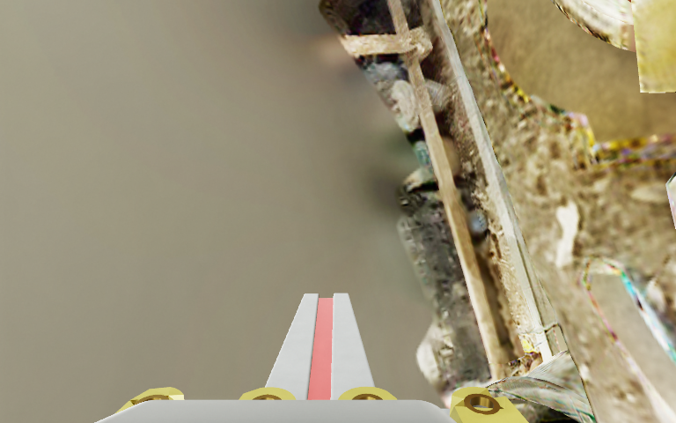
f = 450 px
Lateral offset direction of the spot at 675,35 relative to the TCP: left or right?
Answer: right
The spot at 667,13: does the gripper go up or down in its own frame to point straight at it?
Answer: up
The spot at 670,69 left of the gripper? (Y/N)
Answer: N
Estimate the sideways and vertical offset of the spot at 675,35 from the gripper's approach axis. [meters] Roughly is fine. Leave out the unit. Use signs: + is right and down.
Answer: (0.10, -0.09)
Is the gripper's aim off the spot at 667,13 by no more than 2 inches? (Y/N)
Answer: N
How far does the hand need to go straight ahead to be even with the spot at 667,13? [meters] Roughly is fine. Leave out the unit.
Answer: 0.01
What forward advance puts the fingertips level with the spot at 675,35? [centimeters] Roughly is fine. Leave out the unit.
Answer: 1
